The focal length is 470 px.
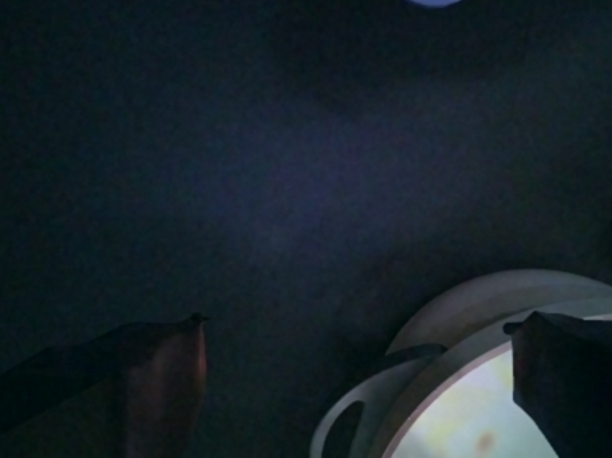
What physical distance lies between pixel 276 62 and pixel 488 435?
157 mm

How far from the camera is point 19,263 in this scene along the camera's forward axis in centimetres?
17.1

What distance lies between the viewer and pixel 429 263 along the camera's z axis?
0.547 feet

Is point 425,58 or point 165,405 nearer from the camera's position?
point 165,405

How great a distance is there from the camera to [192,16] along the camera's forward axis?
149 mm

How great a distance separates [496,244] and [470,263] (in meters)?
0.011

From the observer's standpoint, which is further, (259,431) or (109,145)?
(259,431)

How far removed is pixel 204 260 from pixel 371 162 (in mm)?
68

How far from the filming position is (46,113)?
0.157 metres

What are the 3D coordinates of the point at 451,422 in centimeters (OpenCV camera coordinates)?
(5.6, 7.4, 17.9)

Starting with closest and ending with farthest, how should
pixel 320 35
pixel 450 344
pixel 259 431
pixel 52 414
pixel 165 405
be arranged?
pixel 52 414 → pixel 165 405 → pixel 450 344 → pixel 320 35 → pixel 259 431

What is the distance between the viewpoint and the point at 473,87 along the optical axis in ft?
0.496

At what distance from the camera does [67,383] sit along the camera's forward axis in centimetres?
4.3

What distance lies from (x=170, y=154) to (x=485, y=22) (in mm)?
110

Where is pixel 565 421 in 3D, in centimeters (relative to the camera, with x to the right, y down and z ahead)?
(3.3, 2.4, 5.9)

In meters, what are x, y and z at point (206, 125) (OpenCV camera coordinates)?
(-0.033, -0.034, 0.157)

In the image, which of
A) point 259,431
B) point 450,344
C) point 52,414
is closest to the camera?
point 52,414

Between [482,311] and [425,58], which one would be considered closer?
[482,311]

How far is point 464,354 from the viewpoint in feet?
0.363

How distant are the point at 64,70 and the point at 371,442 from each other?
0.146 m

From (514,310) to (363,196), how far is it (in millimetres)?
62

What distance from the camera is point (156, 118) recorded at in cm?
15.7

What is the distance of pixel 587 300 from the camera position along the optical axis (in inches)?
4.35
